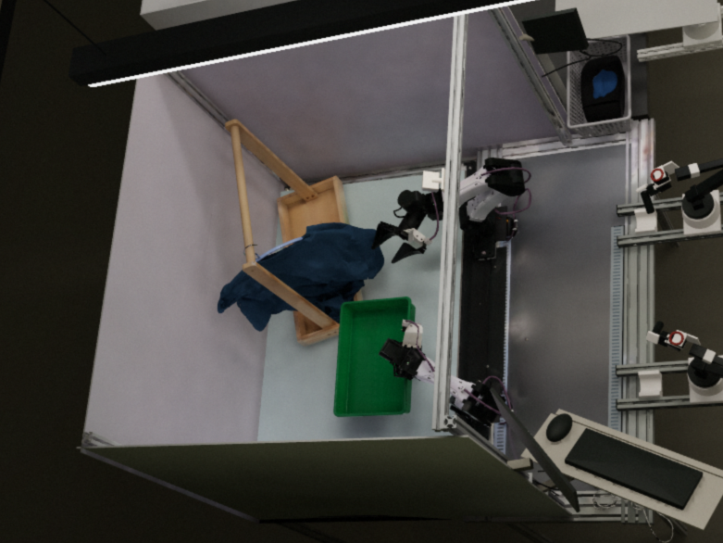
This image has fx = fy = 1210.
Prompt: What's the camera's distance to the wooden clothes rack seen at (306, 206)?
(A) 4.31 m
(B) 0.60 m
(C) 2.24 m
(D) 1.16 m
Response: A

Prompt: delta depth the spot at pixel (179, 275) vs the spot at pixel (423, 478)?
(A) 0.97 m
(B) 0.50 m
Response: B

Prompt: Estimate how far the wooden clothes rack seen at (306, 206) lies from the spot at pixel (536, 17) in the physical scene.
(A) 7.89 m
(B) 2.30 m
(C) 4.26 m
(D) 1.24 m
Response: D

